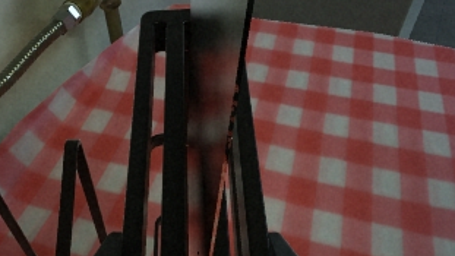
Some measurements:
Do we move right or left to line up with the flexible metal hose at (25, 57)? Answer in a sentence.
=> To center on the flexible metal hose at (25, 57), the arm must translate left.
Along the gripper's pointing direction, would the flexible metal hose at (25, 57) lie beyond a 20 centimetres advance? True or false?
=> True
